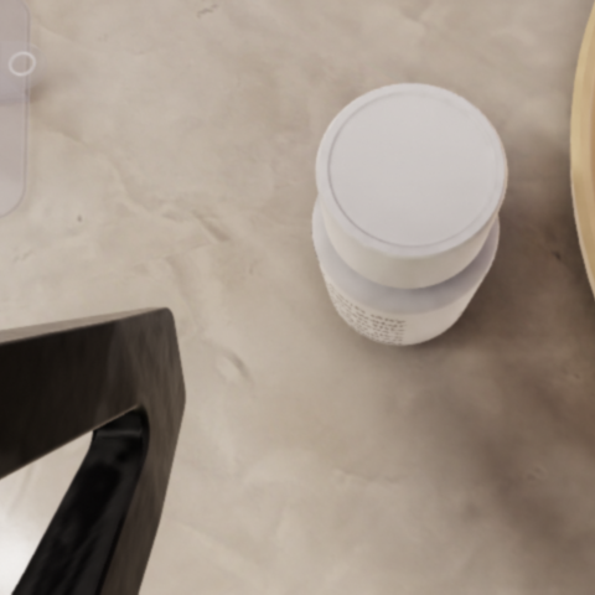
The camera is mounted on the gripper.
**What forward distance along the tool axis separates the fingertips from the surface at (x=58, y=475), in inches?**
Roughly 1.4 inches ahead of the tips.

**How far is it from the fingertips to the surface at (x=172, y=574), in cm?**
The fingertips are 8.8 centimetres from the surface at (x=172, y=574).

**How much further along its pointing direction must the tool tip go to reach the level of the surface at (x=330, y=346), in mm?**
I'd say 54 millimetres.

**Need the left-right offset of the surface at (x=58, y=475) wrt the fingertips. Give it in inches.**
From here, 3.0 inches to the left.

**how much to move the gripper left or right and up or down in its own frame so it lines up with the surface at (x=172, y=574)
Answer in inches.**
The alignment correction needed for the surface at (x=172, y=574) in the gripper frame is 2.0 inches to the left and 2.7 inches down.

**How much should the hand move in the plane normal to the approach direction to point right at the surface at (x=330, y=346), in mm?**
The alignment correction needed for the surface at (x=330, y=346) in the end effector's frame is 18 millimetres to the left and 30 millimetres down.

